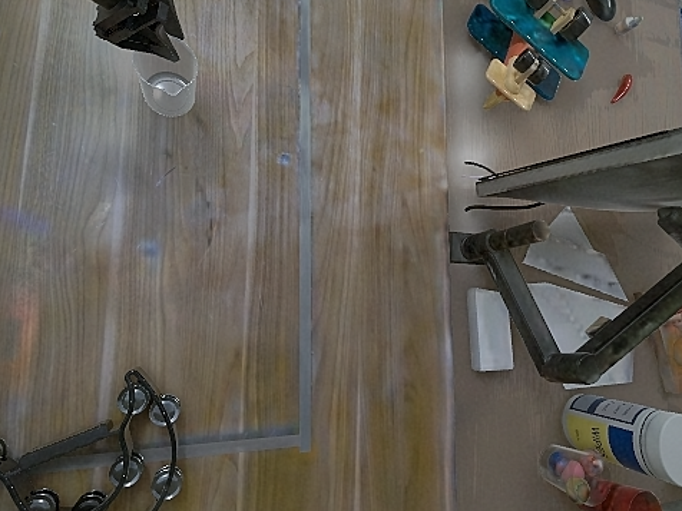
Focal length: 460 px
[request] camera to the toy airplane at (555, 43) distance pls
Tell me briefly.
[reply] About 87.6 centimetres.
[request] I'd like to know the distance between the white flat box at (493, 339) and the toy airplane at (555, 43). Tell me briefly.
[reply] ~60.2 centimetres
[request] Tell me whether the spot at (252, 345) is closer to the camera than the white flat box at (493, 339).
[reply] Yes.
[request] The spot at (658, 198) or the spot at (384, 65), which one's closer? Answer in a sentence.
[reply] That's the spot at (658, 198).
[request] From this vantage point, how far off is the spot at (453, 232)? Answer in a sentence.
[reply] I'd estimate 84.5 centimetres.
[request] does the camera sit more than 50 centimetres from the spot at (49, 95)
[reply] Yes.
